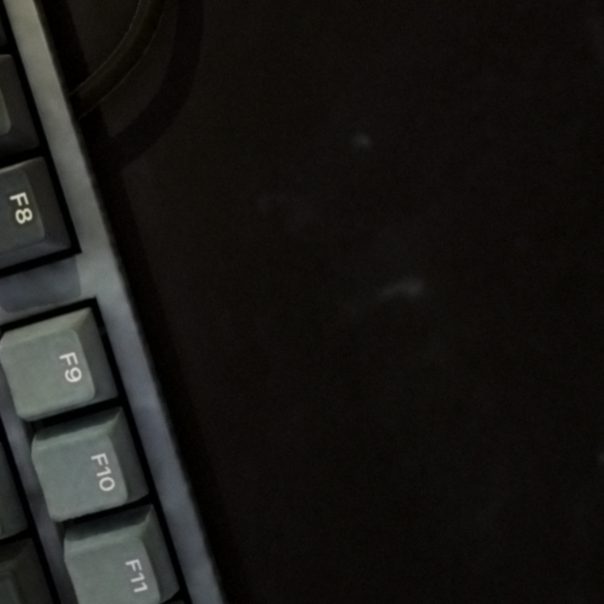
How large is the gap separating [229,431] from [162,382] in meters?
0.017

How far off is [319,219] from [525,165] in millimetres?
43

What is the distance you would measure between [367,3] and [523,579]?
122mm

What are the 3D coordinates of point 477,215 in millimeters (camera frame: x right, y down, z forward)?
(36, -18, 239)

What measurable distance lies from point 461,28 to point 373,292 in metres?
0.056

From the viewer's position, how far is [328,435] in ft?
0.797

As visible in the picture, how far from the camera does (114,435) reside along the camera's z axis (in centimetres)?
20.6

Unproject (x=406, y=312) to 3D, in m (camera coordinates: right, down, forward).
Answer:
(0.021, 0.002, 0.241)

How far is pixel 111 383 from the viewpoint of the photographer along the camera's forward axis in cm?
21.3

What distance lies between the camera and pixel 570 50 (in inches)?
9.30

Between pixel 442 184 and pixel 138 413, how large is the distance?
7.7 centimetres

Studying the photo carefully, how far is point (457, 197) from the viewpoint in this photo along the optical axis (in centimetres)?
23.9

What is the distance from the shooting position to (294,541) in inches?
9.63

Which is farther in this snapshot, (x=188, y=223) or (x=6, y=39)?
(x=188, y=223)

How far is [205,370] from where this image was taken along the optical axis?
0.793 feet

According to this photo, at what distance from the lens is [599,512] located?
0.244 metres

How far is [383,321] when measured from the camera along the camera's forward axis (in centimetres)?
24.1

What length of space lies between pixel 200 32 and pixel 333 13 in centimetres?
2.7

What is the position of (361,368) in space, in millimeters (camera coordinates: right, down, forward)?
(12, 14, 242)
